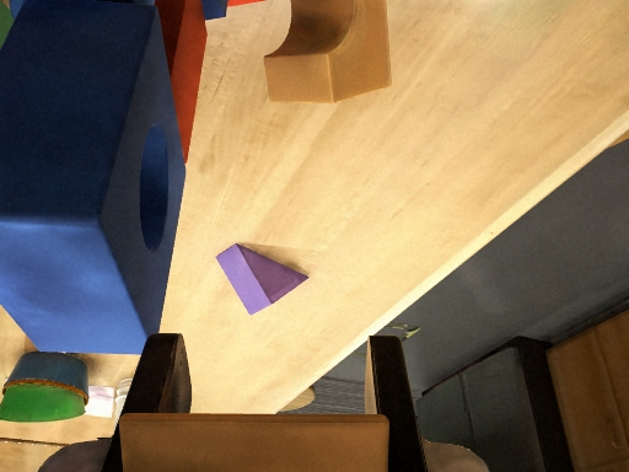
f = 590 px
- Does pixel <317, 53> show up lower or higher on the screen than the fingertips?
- Higher.
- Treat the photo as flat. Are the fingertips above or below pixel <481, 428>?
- Above.
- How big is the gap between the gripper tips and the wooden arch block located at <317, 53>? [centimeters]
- ~13.2 cm.
